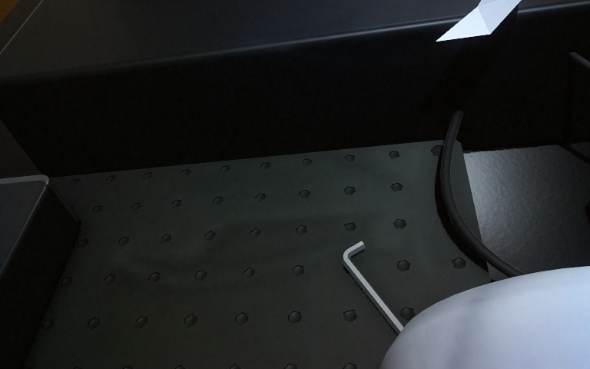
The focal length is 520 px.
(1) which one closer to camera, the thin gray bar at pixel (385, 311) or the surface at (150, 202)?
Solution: the thin gray bar at pixel (385, 311)
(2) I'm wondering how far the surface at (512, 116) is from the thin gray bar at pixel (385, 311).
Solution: around 13.5 centimeters
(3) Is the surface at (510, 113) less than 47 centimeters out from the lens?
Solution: yep
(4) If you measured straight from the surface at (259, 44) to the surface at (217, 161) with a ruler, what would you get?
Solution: around 8.8 centimeters
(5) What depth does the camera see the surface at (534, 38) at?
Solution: around 25.1 centimeters
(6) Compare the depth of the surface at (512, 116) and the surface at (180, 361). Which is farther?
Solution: the surface at (512, 116)
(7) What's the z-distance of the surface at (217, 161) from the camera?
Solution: around 32.5 centimeters
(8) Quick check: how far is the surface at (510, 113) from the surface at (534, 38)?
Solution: around 4.6 centimeters
